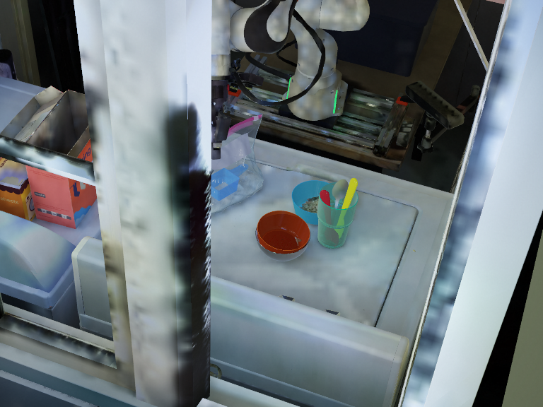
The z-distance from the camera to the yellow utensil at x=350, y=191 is 1.98 m.
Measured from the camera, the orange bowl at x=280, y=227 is 2.04 m away.
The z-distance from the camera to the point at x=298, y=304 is 1.69 m.
